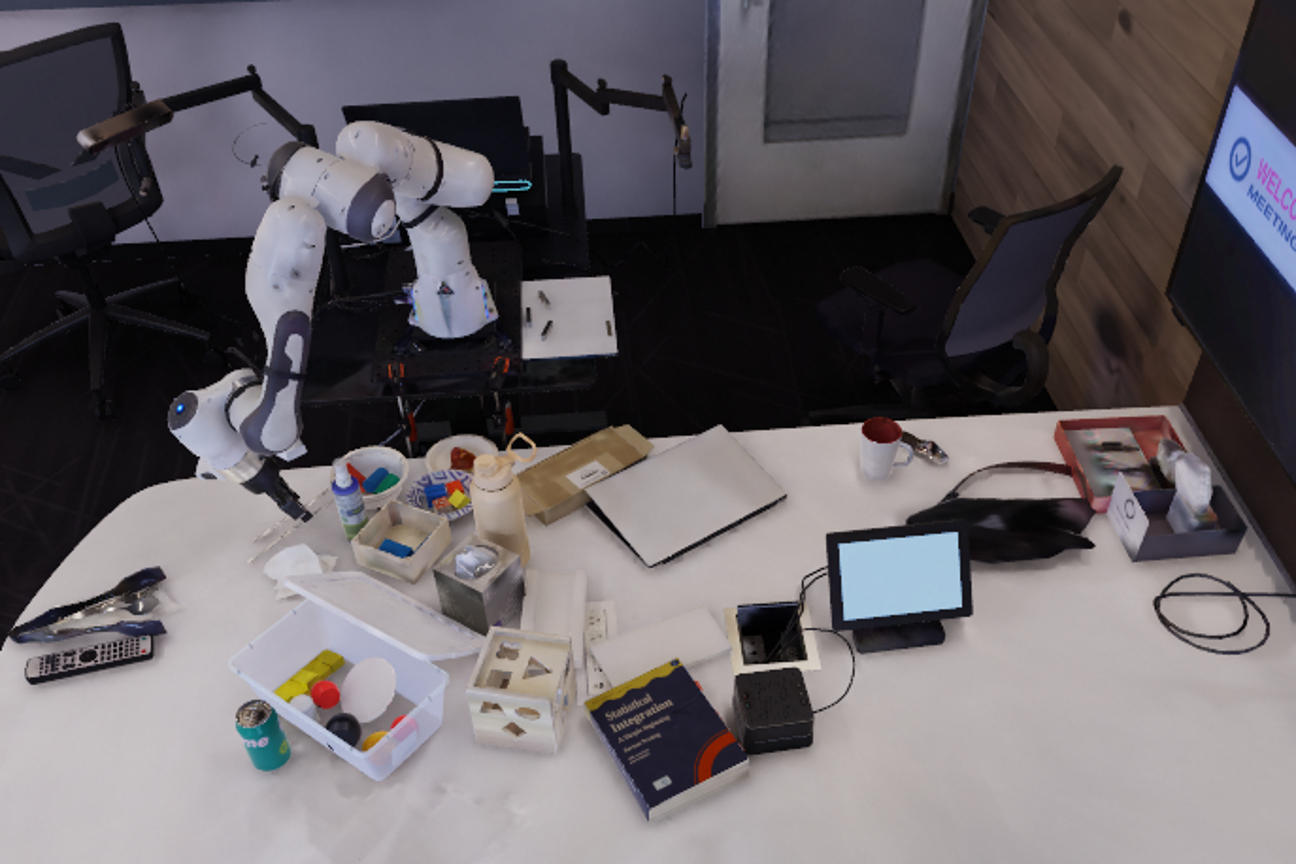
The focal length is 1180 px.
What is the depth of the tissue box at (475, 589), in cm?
219.5
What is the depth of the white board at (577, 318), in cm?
255.7
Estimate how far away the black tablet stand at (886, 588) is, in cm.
214.4
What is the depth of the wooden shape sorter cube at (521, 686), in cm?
197.0
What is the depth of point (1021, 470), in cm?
248.1
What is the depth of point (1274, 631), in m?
2.178
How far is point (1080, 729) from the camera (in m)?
2.011
